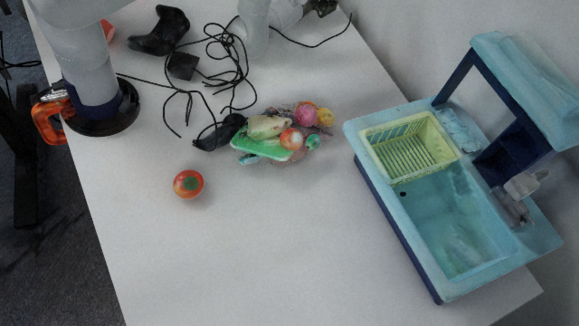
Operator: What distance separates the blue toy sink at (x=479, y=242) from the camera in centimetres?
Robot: 93.1cm
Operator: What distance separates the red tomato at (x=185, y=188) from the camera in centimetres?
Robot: 85.6cm
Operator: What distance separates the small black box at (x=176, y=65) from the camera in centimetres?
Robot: 99.8cm
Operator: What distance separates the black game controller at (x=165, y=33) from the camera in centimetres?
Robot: 104.2cm
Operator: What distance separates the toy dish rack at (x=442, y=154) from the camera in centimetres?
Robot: 95.1cm
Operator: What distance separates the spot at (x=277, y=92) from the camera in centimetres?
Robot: 106.2cm
